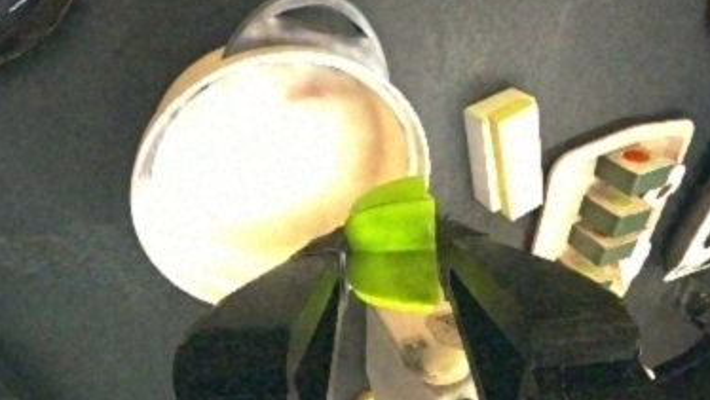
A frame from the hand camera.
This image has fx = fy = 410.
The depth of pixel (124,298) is 0.23 m.
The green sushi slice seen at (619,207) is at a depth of 0.30 m.
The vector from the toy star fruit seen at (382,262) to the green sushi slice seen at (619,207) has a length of 0.26 m.
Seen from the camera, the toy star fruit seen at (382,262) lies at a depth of 0.12 m.
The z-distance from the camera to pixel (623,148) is 0.30 m.
